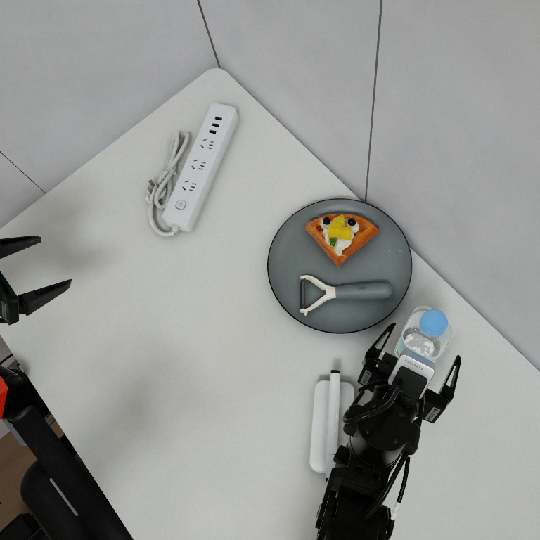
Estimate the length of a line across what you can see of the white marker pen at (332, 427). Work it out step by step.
Real span ≈ 8.5 cm
Edges: (331, 454), (334, 391)
Span in the image = √((334 - 331)² + (454 - 391)²) = 63 px
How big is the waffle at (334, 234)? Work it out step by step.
Real span ≈ 7.4 cm
Edges: (321, 247), (356, 215)
Span in the image = √((356 - 321)² + (247 - 215)²) = 47 px
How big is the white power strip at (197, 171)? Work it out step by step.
Real span ≈ 24.7 cm
Edges: (173, 231), (226, 105)
Span in the image = √((226 - 173)² + (231 - 105)²) = 137 px
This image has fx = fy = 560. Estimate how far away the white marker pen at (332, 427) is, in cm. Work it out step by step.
Distance from the camera = focal length · real span / span in the image = 560 · 8.5 / 63 = 75.6 cm
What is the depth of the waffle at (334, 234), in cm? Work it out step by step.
Distance from the camera = focal length · real span / span in the image = 560 · 7.4 / 47 = 88.2 cm
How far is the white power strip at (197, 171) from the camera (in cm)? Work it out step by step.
Distance from the camera = focal length · real span / span in the image = 560 · 24.7 / 137 = 101.0 cm
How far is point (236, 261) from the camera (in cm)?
92.9
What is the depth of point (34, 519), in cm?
139.0
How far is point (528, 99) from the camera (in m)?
0.463
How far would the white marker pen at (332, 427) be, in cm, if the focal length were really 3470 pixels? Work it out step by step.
Distance from the camera = focal length · real span / span in the image = 3470 · 8.5 / 63 = 468.2 cm
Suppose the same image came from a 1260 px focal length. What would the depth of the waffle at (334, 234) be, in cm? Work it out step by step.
Distance from the camera = focal length · real span / span in the image = 1260 · 7.4 / 47 = 198.4 cm
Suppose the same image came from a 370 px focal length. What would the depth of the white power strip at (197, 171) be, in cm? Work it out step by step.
Distance from the camera = focal length · real span / span in the image = 370 · 24.7 / 137 = 66.7 cm
